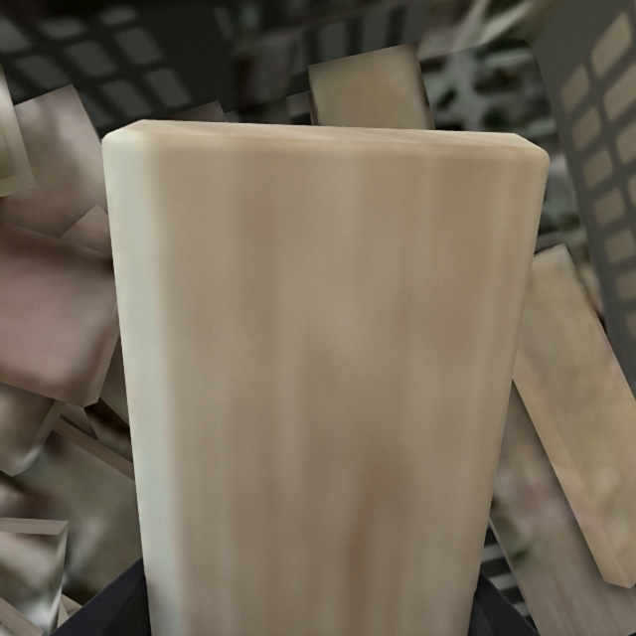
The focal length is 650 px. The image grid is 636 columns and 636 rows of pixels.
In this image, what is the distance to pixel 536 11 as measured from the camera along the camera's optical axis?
0.944 ft

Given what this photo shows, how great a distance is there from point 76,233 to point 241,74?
0.334 ft

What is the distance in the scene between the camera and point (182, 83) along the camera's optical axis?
0.27 metres

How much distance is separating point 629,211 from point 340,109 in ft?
0.43

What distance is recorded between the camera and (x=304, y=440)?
82mm

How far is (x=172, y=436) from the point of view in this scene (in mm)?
83

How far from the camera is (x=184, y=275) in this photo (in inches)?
2.91

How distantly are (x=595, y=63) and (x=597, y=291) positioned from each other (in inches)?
4.16

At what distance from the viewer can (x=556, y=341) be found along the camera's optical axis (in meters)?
0.29

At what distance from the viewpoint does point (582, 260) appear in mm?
313

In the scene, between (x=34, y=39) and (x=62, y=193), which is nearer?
(x=34, y=39)

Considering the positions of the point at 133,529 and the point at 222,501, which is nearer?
the point at 222,501

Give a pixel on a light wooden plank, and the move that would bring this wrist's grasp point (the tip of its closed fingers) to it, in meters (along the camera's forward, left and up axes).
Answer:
[367,420], offset (-0.022, -0.007, 0.031)

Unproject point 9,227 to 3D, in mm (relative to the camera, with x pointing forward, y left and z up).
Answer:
(202, 96, 28)

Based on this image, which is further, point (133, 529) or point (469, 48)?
point (469, 48)

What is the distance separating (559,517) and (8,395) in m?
0.24

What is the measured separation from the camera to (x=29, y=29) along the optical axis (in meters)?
0.21

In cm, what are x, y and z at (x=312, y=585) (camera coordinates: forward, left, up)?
(9.2, 0.1, -3.8)
